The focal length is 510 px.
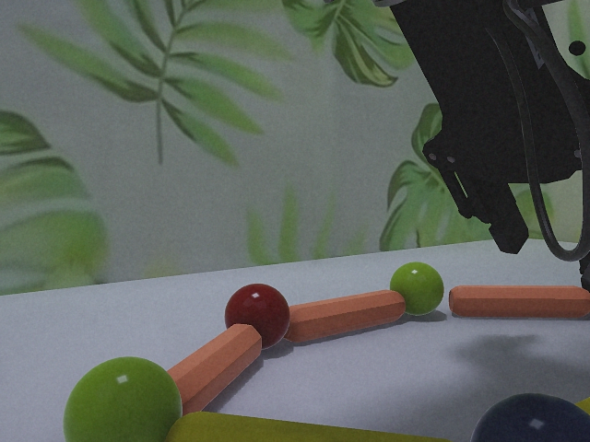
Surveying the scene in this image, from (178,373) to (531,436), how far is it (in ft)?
0.381

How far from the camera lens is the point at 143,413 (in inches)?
5.55

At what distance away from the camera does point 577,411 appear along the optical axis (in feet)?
0.397

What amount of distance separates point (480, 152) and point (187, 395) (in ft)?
0.521

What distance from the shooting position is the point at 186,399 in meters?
0.173

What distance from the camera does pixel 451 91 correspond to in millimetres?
214

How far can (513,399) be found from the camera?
0.419 ft

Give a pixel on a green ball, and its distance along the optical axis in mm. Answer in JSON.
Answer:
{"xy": [422, 299], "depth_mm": 311}

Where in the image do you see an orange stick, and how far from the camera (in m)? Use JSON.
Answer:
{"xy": [309, 319], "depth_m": 0.271}

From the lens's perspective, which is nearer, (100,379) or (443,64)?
(100,379)

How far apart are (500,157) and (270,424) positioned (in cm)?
15.1

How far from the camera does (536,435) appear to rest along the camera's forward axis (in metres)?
0.115

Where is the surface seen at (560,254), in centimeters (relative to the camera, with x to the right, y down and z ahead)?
(7.5, 1.0, 14.5)

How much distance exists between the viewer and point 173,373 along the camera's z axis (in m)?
0.182

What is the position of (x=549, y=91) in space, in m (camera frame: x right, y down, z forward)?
(0.096, -0.049, 0.194)

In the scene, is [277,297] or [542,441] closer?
[542,441]

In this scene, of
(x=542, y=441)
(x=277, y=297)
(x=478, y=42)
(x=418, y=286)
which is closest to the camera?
(x=542, y=441)

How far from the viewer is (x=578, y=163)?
198 mm

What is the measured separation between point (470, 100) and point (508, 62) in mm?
32
